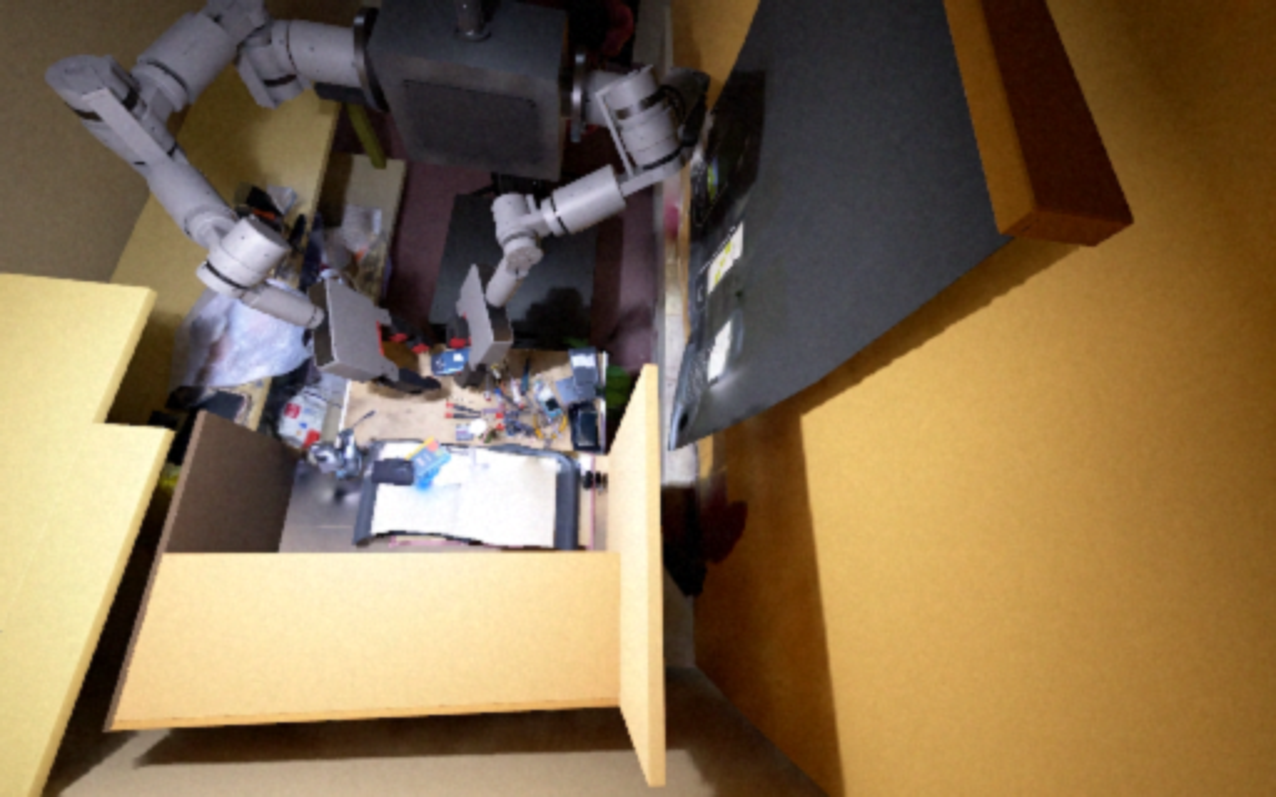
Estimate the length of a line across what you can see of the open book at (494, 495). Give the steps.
True size ~ 42.9 cm
Opposite edges: (361, 491), (580, 498)
Apparent size = sqrt((580 - 361)**2 + (498 - 491)**2) = 219 px
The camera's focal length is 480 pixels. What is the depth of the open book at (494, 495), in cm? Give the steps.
Depth = focal length * true size / apparent size = 480 * 42.9 / 219 = 94.0 cm
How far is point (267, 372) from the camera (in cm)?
123.4
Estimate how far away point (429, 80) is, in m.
0.852
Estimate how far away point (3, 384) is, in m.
0.669
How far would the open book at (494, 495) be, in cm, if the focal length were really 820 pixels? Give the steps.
Depth = focal length * true size / apparent size = 820 * 42.9 / 219 = 160.6 cm
